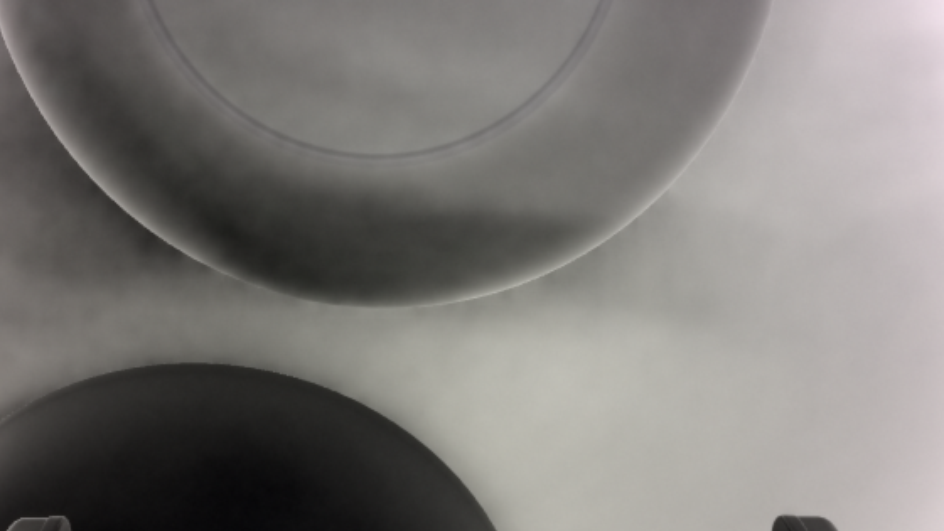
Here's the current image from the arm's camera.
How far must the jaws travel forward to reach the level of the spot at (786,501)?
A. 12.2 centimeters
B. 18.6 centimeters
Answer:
A
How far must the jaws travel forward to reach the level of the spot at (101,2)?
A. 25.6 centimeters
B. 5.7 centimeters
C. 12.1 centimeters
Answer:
B
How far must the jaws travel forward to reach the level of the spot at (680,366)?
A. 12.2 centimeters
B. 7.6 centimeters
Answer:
A
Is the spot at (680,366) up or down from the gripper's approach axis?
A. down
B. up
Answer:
A
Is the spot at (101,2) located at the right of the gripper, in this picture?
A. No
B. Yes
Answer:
A
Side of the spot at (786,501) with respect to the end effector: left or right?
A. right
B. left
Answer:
A
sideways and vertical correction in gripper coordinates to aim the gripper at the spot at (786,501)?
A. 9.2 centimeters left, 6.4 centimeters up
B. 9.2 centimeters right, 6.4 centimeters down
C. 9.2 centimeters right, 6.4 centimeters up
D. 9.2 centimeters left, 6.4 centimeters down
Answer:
B
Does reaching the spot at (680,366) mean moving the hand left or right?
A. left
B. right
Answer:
B
